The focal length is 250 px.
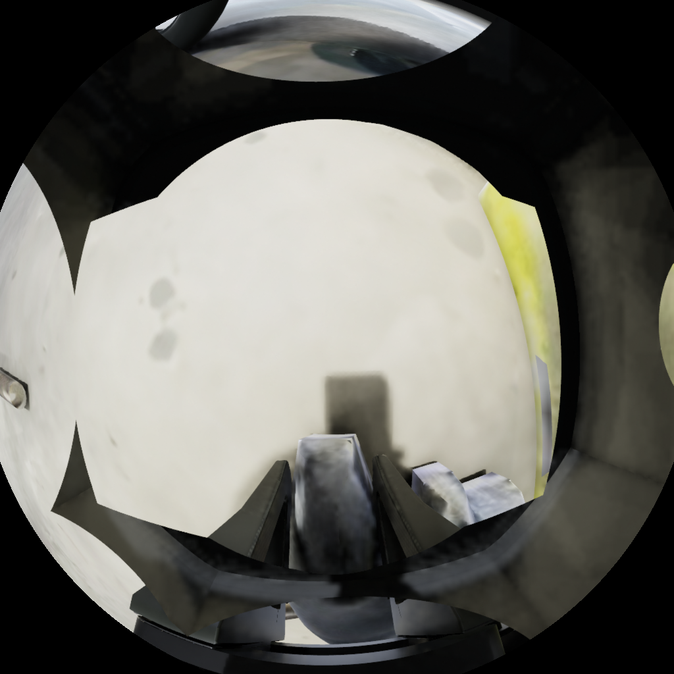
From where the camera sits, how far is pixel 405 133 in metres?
0.157

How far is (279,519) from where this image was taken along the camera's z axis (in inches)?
2.95

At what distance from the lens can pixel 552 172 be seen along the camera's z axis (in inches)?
0.42

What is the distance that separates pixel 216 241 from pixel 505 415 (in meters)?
0.220

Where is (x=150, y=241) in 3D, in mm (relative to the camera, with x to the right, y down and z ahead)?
(-135, -70, 135)

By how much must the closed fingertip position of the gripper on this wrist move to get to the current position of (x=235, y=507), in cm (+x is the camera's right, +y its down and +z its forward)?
(-6.0, 5.0, 2.3)

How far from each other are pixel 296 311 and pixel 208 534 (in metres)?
0.162

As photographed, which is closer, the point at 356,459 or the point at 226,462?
the point at 356,459

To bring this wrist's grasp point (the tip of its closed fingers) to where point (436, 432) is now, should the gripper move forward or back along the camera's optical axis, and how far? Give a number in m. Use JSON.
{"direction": "forward", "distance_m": 0.035}

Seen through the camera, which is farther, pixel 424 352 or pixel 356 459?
pixel 424 352

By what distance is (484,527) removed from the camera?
0.011 m

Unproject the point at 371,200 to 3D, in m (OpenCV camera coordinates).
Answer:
(0.023, -0.090, 0.145)

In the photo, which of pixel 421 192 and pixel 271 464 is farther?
pixel 421 192

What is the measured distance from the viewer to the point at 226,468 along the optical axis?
12.1 centimetres

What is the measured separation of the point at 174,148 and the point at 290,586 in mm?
30

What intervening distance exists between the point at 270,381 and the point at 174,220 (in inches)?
5.30

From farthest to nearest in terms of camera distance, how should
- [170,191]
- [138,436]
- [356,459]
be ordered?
[170,191]
[138,436]
[356,459]

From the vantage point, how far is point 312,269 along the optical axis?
0.137 metres

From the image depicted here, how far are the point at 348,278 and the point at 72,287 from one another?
0.801 feet

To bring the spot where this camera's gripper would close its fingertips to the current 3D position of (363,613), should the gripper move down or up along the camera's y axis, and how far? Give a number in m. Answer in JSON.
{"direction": "down", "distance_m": 0.066}

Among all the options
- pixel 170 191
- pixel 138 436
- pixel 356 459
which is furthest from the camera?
pixel 170 191

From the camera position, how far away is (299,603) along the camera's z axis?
0.065 meters

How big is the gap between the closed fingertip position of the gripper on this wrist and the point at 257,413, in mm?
53

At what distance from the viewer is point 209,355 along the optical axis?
5.05 inches

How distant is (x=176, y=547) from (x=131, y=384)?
170 millimetres

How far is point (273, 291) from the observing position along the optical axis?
0.442 feet

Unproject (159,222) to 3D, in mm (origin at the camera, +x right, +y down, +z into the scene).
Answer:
(-131, -85, 137)
